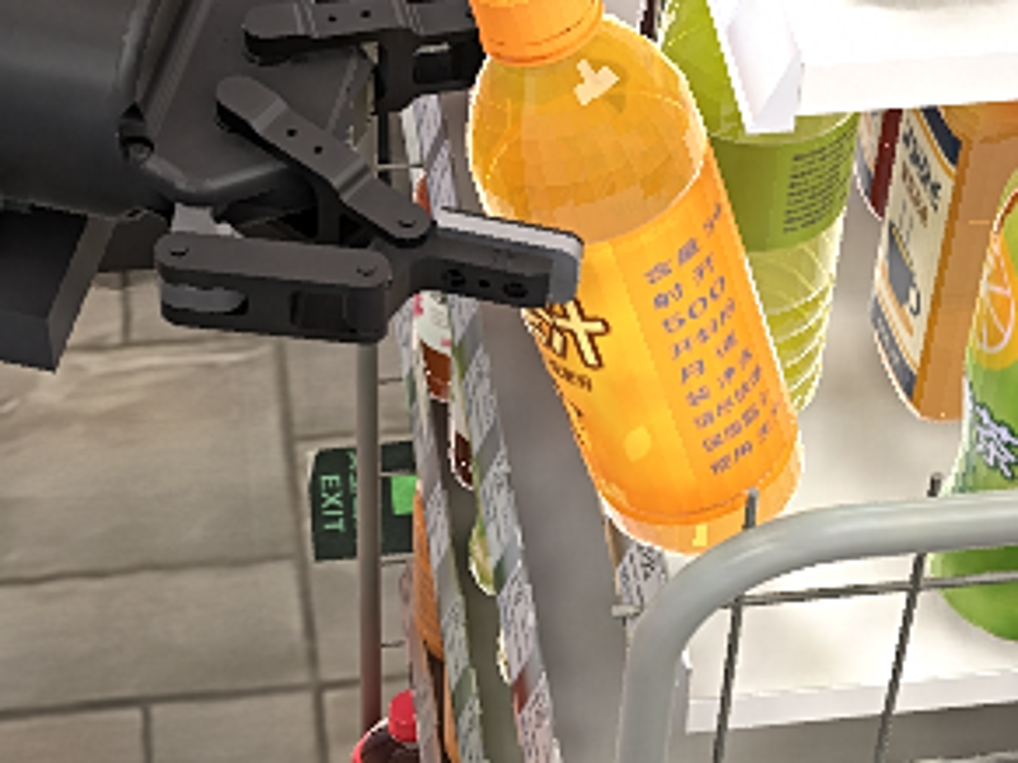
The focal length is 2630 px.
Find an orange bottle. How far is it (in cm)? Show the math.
Position in the image: (627, 362)
Edges: (531, 328), (744, 251)
Size in the image = √((744 - 531)² + (328 - 251)²) = 226 px
Physical size ≈ 6.2 cm
Depth = focal length · physical size / size in the image = 2630 · 6.2 / 226 = 72.2 cm
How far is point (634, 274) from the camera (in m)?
0.686
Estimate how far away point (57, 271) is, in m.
0.740
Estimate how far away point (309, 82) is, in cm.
70.1
